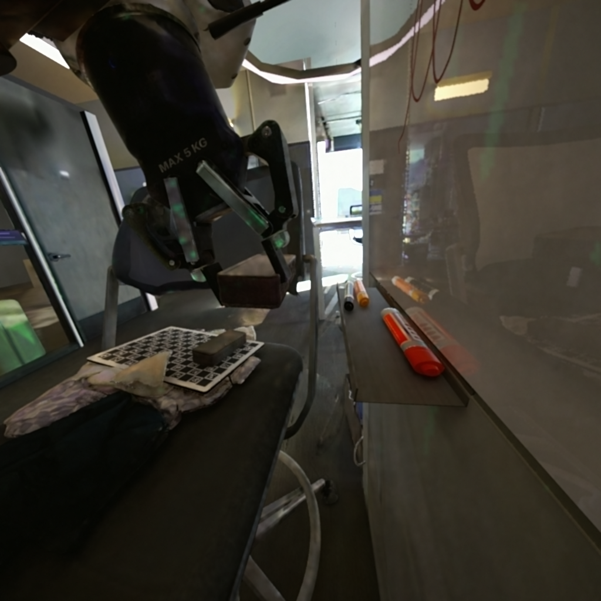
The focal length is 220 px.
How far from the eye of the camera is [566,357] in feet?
0.297

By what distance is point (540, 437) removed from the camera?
0.104m

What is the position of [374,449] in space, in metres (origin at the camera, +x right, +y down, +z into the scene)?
(0.194, 0.388, 0.581)

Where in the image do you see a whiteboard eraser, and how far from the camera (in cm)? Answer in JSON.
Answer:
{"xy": [242, 283], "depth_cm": 17.3}

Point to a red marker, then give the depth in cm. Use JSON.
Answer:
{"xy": [398, 327], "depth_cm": 24.6}

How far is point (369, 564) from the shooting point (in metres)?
0.697

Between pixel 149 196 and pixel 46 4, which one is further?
pixel 149 196

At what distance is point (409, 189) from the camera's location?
24.5 cm

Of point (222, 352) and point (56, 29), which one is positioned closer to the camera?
point (56, 29)

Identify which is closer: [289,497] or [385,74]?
[385,74]

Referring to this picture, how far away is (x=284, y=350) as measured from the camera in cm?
52.5

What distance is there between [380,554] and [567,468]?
2.540 ft

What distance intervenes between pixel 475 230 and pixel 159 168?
222mm

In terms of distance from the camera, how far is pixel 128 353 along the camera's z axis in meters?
0.477

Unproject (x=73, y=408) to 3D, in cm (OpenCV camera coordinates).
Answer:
(-36.9, 17.6, 36.2)

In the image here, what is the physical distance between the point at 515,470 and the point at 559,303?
9.5 centimetres

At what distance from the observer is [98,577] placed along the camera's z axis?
200 millimetres

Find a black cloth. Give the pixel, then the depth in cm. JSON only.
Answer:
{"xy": [81, 473], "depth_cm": 24.3}

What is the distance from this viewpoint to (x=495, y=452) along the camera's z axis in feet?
0.441

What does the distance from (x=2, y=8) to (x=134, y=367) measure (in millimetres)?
411
